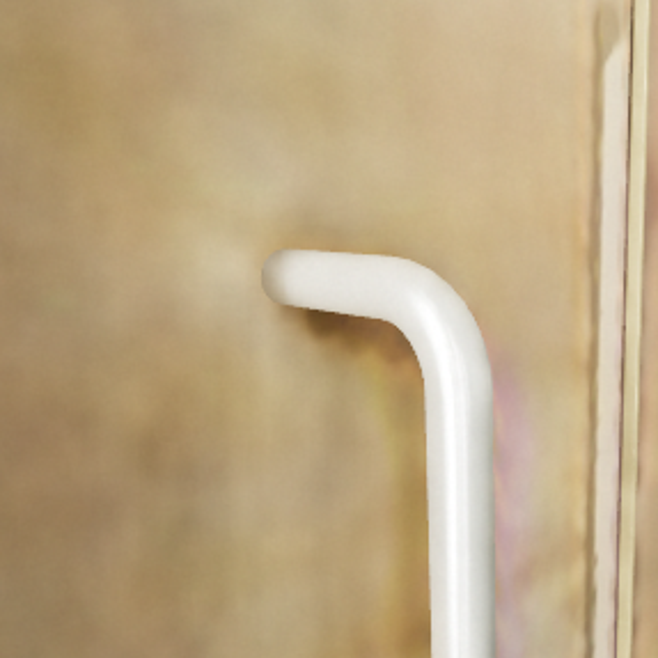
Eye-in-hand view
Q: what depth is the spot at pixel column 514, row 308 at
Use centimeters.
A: 15.1 centimeters.
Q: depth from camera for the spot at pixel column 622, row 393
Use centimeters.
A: 18.3 centimeters.
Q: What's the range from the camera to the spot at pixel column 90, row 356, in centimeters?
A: 10.0 centimeters.
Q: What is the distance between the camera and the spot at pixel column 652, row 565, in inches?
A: 7.7 inches.
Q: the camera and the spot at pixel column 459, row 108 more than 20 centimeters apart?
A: No.
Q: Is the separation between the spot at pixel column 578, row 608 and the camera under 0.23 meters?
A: Yes.
